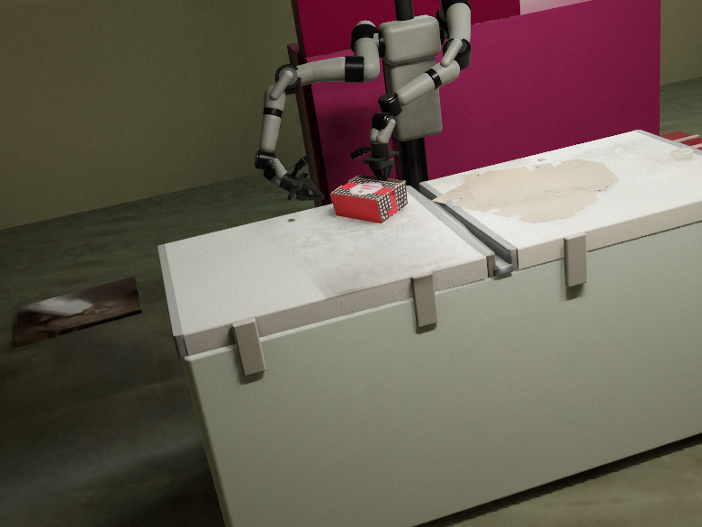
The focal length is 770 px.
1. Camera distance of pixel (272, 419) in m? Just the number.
2.02
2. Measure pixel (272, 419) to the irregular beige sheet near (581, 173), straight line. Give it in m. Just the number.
1.23
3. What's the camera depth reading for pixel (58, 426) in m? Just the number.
3.11
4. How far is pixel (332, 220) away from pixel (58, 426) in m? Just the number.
1.55
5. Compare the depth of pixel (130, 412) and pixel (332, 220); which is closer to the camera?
pixel (332, 220)
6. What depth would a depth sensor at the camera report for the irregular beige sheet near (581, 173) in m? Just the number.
2.45
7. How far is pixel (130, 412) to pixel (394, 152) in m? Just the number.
1.58
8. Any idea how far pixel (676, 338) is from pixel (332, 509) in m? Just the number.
1.12
